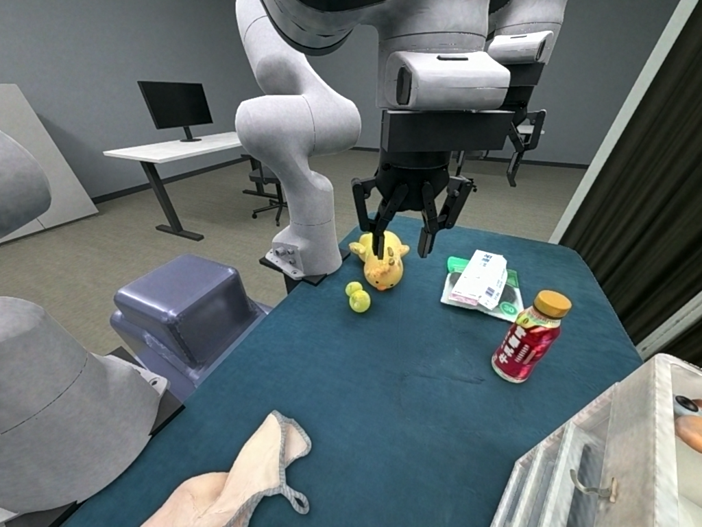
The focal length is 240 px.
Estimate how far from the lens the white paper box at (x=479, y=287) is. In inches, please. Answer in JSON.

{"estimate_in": 20.7}

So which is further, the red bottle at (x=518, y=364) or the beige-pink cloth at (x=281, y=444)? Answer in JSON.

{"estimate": "red bottle"}

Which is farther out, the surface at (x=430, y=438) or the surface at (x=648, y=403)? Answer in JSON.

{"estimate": "surface at (x=430, y=438)"}

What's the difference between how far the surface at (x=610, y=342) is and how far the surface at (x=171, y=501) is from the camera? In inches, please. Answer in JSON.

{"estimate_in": 7.9}

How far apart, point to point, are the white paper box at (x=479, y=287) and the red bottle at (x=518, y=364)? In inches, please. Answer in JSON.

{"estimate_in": 7.2}

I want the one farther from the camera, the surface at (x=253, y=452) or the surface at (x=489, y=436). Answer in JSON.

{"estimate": "surface at (x=489, y=436)"}

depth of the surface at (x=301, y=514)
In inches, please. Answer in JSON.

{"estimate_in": 10.9}

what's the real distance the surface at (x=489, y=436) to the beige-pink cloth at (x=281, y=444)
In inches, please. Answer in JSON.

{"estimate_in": 11.3}

